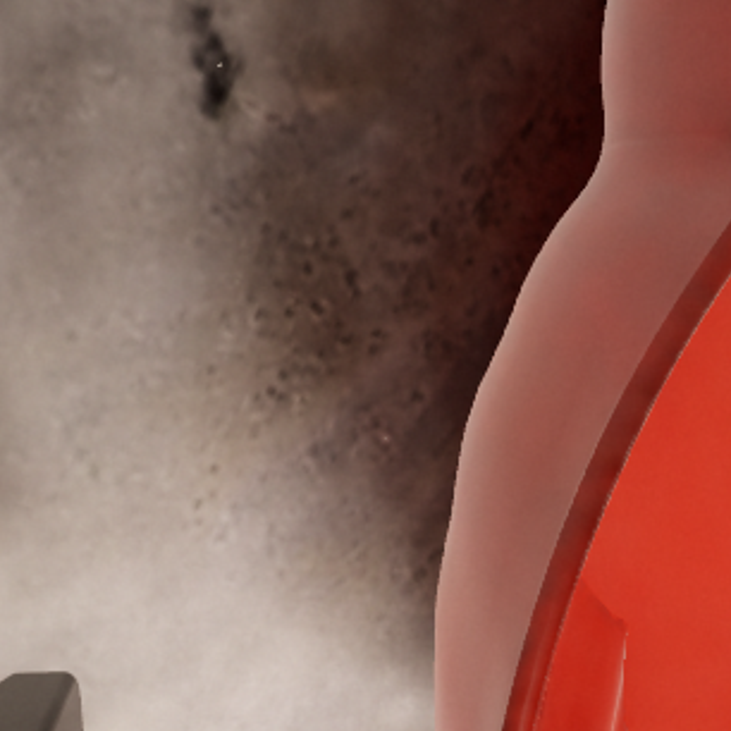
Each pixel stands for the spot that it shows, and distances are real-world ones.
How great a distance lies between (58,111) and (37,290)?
0.044ft

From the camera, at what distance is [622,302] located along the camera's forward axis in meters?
0.106

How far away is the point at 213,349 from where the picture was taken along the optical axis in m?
0.144

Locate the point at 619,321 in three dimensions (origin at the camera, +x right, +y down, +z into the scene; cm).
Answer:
(1.5, -0.3, 10.4)

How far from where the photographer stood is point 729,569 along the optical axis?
0.651 feet

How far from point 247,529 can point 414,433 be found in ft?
0.066

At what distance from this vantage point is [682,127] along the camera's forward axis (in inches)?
4.58

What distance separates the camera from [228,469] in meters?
0.148

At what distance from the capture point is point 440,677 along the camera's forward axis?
0.396 feet

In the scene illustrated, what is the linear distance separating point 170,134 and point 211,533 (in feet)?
0.114

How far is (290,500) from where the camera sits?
0.154 meters

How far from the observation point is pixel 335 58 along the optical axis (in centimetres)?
14.5

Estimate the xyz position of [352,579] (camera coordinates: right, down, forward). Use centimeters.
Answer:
(-0.1, 2.0, 16.1)

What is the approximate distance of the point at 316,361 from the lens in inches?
5.97

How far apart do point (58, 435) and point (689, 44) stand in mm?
56

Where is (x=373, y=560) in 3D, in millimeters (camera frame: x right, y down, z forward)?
(1, 18, 163)
